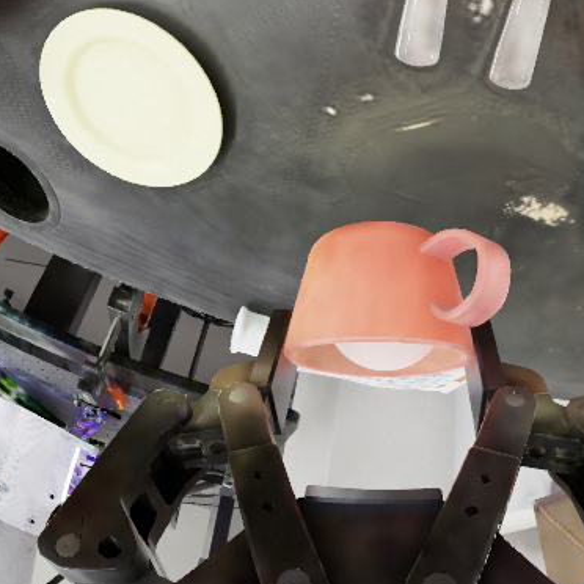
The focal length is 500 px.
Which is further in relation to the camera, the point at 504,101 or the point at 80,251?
the point at 80,251

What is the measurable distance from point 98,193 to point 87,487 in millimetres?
204

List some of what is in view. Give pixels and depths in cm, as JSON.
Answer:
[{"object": "yellow plate", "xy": [131, 132], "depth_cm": 22.5}, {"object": "mug", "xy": [374, 267], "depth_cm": 13.8}]

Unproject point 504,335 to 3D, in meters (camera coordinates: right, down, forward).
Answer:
(0.136, 0.033, 0.308)

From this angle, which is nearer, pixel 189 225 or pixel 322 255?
pixel 322 255

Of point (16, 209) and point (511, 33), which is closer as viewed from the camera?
point (511, 33)

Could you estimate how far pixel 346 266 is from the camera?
0.464 ft

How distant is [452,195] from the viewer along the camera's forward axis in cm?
21.5

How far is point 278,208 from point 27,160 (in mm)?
157

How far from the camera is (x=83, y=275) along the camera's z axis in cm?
61.9

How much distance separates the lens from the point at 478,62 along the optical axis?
0.157 m

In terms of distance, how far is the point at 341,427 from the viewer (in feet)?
4.037

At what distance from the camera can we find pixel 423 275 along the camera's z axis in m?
0.137

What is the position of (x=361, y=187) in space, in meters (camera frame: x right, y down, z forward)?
(0.032, -0.048, 0.224)

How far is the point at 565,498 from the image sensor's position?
71.5cm

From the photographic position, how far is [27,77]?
21.4 centimetres

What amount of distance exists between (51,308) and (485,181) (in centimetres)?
55.2

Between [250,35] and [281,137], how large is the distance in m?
0.050
